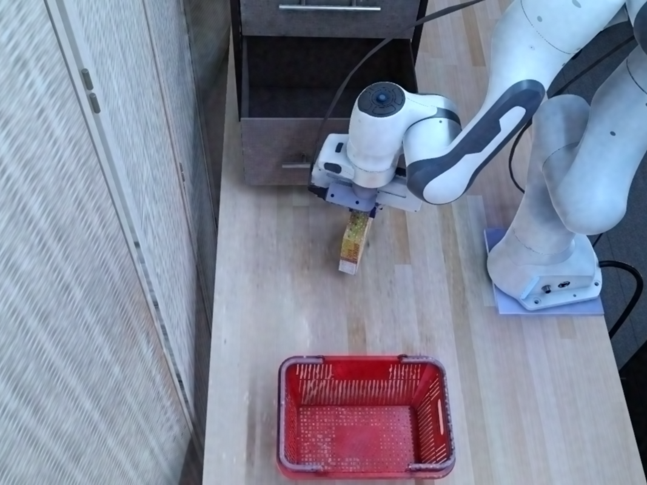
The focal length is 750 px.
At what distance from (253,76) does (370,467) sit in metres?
0.883

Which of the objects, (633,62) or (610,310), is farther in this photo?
(610,310)

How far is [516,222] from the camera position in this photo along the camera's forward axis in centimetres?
135.9

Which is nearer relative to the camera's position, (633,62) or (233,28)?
(633,62)

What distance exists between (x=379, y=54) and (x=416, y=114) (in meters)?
0.532

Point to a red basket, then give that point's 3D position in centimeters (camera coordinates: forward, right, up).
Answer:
(351, 366), at (126.3, 4.8, -20.9)

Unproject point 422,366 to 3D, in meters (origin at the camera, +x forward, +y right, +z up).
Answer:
(1.267, 0.167, -0.210)

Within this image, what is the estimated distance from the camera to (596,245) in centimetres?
249.9

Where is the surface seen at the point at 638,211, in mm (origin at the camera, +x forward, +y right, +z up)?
(2582, 1086, 105)

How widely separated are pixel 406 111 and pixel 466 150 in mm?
116

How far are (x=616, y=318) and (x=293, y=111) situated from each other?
4.301 ft

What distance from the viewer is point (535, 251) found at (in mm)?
1355

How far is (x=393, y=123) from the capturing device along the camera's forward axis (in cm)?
112.6

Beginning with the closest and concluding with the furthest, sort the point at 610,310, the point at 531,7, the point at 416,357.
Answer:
the point at 531,7
the point at 416,357
the point at 610,310

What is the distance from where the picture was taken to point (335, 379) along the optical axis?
1287 millimetres

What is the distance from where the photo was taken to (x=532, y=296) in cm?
145.3

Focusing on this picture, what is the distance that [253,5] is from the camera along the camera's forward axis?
143.3 centimetres

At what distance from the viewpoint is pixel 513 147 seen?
56.10 inches
